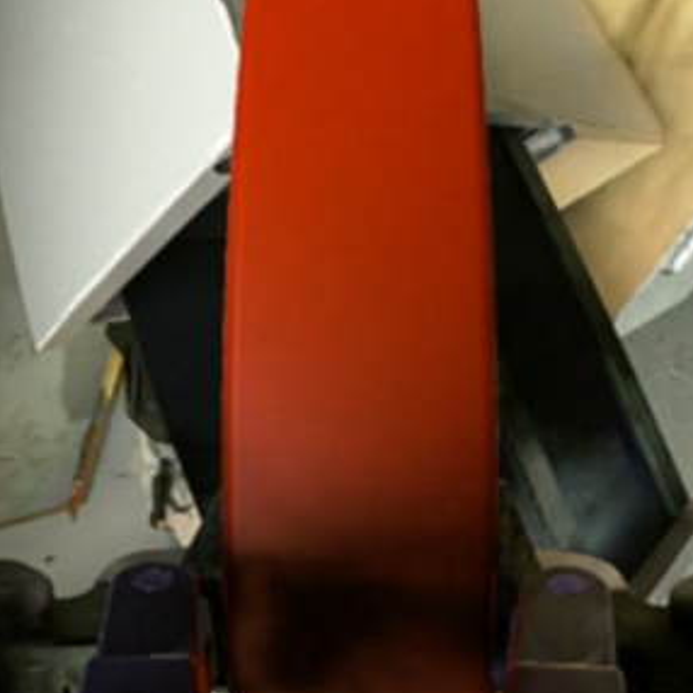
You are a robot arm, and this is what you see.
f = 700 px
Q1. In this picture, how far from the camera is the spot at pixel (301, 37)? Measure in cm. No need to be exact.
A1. 10 centimetres

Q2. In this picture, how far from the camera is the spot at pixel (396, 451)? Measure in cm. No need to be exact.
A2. 10 centimetres

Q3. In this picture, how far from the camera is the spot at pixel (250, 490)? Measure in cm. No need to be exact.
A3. 10 centimetres

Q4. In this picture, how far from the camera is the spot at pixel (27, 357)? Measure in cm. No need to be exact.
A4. 170 centimetres

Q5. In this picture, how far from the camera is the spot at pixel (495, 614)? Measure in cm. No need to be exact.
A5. 9 centimetres

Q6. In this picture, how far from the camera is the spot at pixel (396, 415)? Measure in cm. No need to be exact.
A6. 10 centimetres

